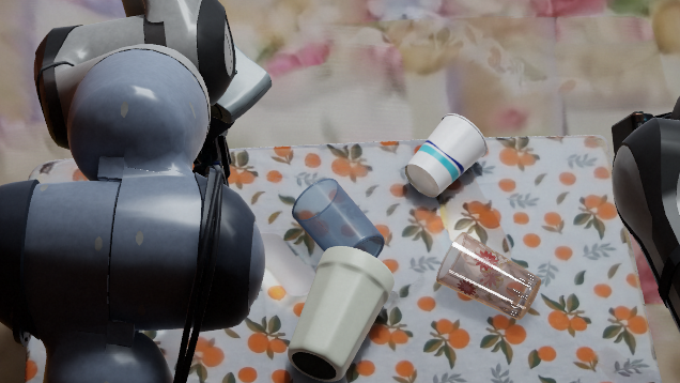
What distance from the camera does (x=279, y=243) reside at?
7.619 feet

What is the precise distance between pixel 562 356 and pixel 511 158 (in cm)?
29.5

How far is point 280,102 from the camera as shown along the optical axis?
2.808 m

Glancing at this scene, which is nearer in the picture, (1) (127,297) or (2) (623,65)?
(1) (127,297)

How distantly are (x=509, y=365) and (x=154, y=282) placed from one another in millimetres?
865

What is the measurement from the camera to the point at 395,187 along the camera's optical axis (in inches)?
93.74

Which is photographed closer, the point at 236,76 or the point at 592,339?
the point at 236,76

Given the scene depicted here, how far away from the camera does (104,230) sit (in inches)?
56.29

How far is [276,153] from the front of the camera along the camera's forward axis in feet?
7.906

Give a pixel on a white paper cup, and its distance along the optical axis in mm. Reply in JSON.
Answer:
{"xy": [464, 141], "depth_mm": 2354}

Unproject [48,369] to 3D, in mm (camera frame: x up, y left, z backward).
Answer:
(-131, 214, -1451)

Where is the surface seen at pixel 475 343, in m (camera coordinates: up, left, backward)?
(-0.173, -0.154, -2.240)

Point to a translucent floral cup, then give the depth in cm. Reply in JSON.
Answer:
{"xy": [468, 260], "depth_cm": 223.9}

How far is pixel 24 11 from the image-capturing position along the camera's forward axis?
2882mm

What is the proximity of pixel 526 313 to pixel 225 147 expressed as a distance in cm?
45.9

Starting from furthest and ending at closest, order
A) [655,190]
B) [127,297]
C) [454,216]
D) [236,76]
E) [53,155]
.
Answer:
[53,155], [454,216], [236,76], [655,190], [127,297]

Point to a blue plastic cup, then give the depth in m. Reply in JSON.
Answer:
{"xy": [323, 219], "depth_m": 2.274}

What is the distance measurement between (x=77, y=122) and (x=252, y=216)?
152 millimetres

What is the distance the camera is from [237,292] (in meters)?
1.441

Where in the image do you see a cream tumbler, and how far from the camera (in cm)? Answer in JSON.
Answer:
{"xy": [328, 324], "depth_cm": 216.3}

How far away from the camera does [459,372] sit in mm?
2214
